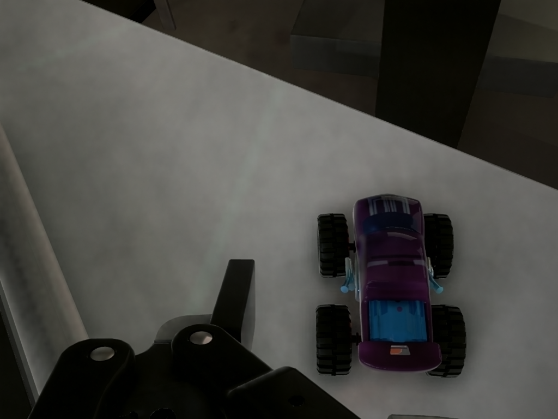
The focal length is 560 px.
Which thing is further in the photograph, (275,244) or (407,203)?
(275,244)

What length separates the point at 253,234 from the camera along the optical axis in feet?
0.826

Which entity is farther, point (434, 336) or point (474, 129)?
point (474, 129)

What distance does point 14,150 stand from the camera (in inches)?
11.29

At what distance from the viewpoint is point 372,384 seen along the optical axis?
21.4 cm

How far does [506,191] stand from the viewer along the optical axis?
10.04 inches

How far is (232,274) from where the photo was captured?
143mm

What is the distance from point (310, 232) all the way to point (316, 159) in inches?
1.58

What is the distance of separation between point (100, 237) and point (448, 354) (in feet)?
0.517

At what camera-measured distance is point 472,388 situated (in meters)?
0.211

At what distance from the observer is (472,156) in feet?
0.874

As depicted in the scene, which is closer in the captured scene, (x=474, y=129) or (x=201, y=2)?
(x=474, y=129)

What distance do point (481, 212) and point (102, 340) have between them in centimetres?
19.0

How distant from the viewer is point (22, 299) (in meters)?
0.204

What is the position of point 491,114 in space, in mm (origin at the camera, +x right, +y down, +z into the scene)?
(465, -208, 1228)

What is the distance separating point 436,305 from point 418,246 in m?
0.031

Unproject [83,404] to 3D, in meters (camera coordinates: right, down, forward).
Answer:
(-0.032, 0.032, 0.092)
